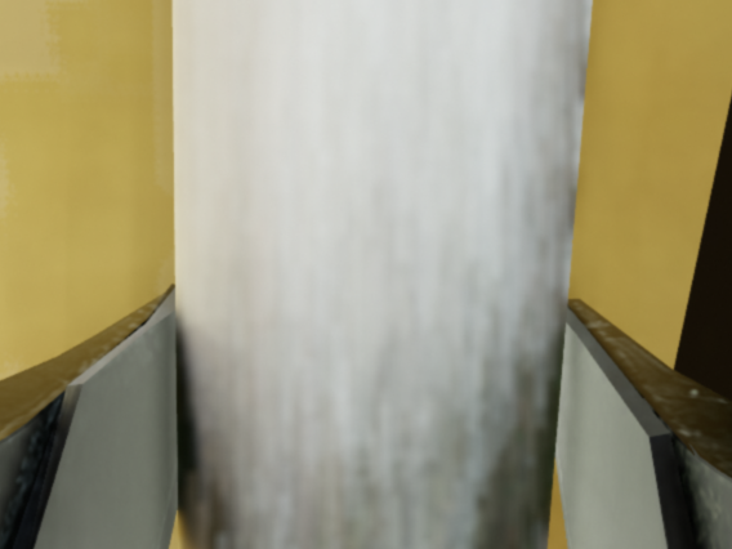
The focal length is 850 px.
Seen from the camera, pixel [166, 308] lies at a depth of 12.9 centimetres.
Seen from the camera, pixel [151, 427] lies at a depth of 12.0 centimetres.
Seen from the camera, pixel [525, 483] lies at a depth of 12.1 centimetres.
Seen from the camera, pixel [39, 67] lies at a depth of 17.4 centimetres.
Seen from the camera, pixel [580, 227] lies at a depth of 21.5 centimetres.
